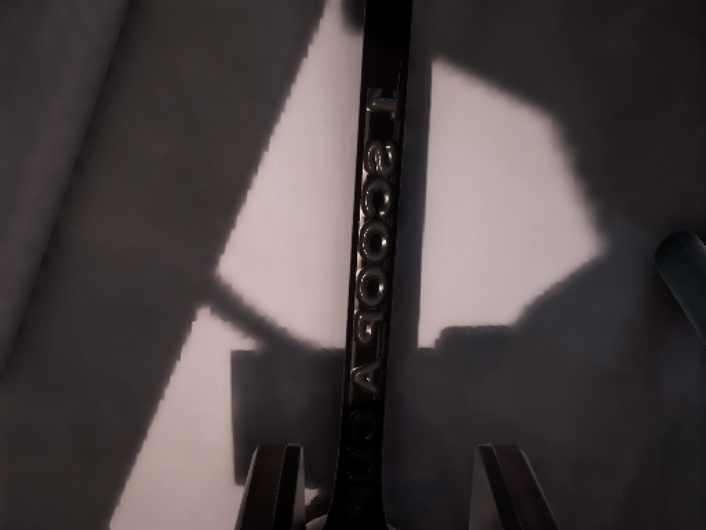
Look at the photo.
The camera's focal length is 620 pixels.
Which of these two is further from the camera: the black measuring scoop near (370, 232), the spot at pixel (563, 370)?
The spot at pixel (563, 370).
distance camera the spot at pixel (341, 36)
Roughly 9.9 cm.
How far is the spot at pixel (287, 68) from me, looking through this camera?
Roughly 10.0 cm.
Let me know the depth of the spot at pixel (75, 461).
Roughly 11.9 cm.
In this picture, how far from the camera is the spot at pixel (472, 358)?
Roughly 11.3 cm.
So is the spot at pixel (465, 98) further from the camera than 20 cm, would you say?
No.
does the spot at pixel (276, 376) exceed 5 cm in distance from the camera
Yes.
